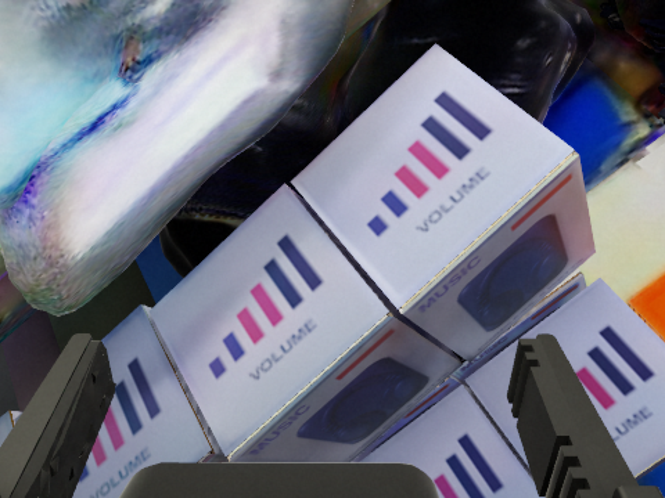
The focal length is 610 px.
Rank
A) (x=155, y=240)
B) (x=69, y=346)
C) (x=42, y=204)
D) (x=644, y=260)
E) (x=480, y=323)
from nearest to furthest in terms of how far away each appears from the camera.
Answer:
(x=69, y=346) < (x=42, y=204) < (x=480, y=323) < (x=644, y=260) < (x=155, y=240)

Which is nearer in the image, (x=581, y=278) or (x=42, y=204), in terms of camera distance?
(x=42, y=204)

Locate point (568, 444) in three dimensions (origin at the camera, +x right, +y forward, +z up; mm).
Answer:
(39, 99, -32)

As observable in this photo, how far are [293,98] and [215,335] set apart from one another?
0.115 meters

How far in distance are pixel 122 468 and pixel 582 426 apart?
0.790 feet

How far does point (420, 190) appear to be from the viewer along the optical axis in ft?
0.868

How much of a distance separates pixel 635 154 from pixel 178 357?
1.645 ft

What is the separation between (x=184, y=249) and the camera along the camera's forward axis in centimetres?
60.3

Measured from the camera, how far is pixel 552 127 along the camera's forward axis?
25.25 inches

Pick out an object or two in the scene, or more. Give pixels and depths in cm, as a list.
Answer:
- stacked box (455,195): 25.7 cm

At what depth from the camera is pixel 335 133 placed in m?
0.572

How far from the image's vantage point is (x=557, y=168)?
0.242 m

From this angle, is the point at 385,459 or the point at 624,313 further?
the point at 385,459

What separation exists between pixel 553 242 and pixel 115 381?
0.740ft

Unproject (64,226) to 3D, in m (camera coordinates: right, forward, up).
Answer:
(-0.123, 0.279, 0.011)

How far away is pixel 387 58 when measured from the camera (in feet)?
1.739

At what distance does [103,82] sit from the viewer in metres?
0.309

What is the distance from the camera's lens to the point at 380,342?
0.263 metres
